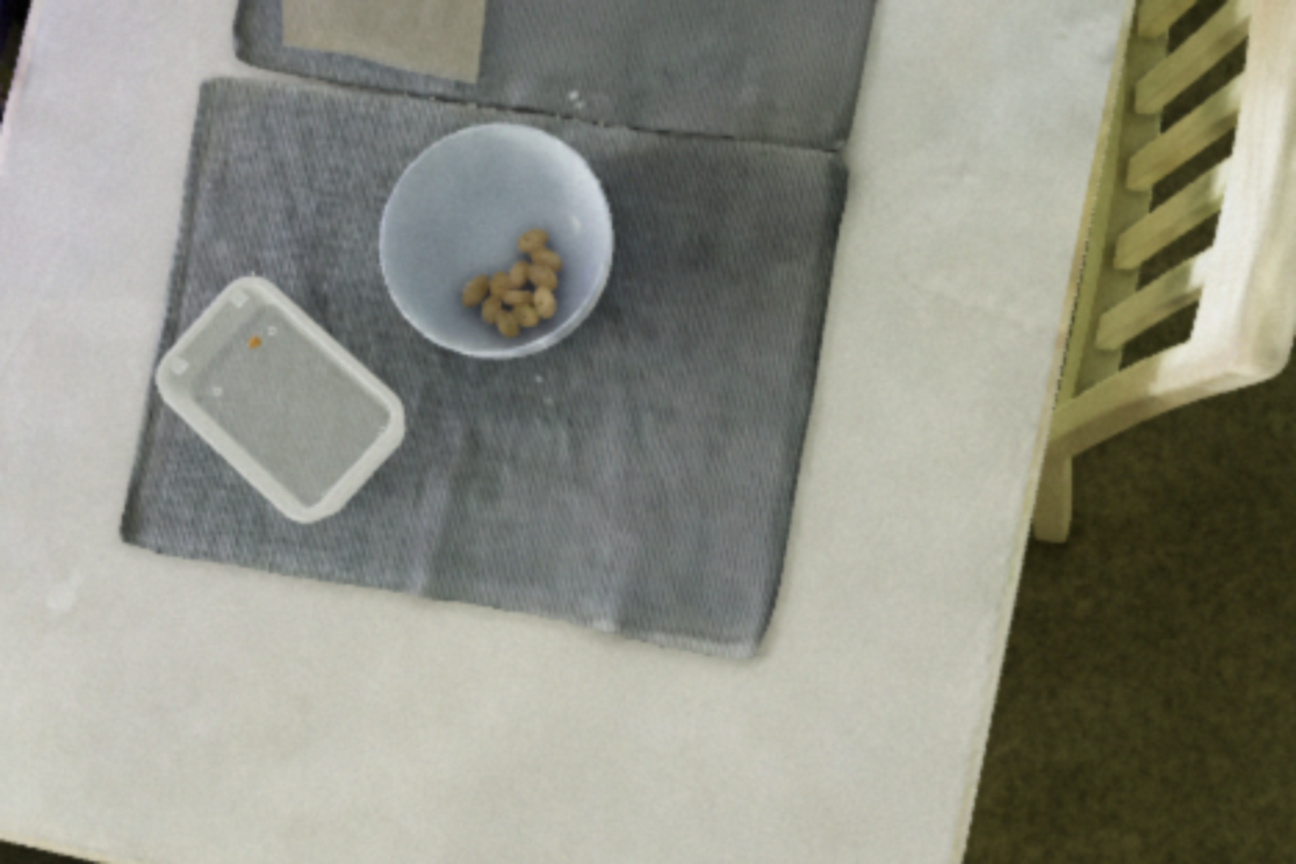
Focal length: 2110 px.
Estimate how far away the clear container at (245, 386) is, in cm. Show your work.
Physical span ≈ 15.7 cm
Edges: (194, 321), (366, 478)
Apparent span = √((366 − 194)² + (478 − 321)²) = 233 px
Depth = focal length × physical span / apparent span = 2110 × 15.7 / 233 = 142.2 cm
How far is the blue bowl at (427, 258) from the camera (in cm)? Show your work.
Physical span ≈ 14.7 cm
Edges: (495, 125), (495, 357)
Apparent span = 357 − 125 = 232 px
Depth = focal length × physical span / apparent span = 2110 × 14.7 / 232 = 133.7 cm
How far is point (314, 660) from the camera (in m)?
1.40
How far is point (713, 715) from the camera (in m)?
1.35
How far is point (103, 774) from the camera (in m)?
1.41
